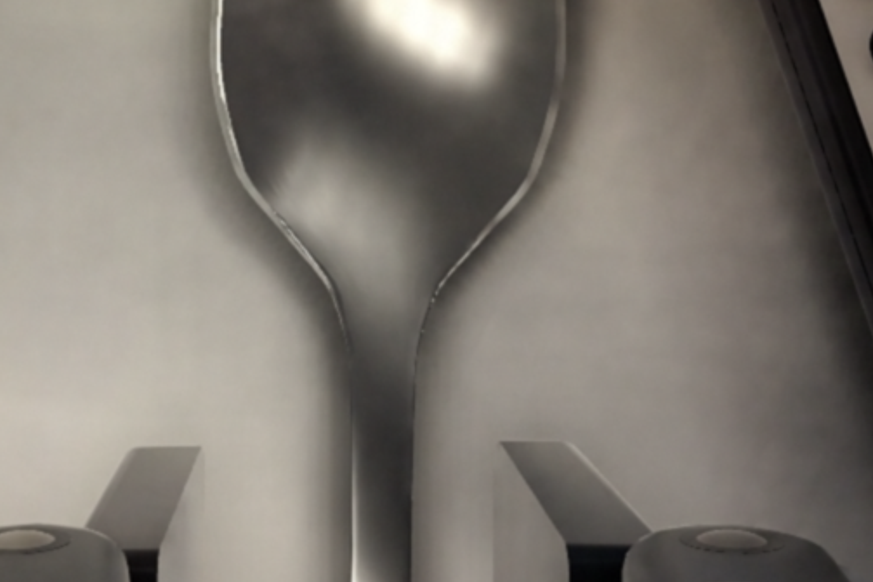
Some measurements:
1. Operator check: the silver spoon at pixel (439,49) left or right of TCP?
right
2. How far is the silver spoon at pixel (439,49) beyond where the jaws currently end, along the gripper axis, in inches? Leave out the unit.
1.5
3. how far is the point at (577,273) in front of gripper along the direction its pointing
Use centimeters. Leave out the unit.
3.9
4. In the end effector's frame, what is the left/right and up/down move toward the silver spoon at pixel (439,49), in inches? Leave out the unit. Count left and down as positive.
[-0.4, -1.8]
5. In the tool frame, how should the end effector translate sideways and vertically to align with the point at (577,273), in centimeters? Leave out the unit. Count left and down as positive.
[-2.6, -2.2]
